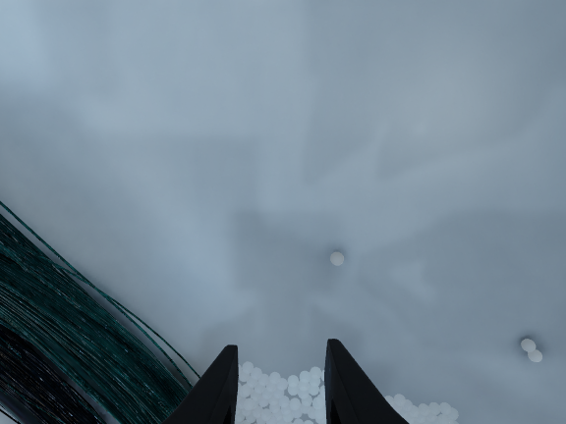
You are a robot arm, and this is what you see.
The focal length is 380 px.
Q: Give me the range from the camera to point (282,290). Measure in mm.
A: Around 169 mm.
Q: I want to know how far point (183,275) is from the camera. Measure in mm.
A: I'd estimate 167 mm.
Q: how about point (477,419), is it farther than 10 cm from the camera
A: Yes.
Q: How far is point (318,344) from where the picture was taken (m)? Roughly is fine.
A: Roughly 0.18 m from the viewpoint.
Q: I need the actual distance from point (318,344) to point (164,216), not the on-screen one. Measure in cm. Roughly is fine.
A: That's roughly 9 cm.
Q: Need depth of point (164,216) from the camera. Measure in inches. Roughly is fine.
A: Approximately 6 in.
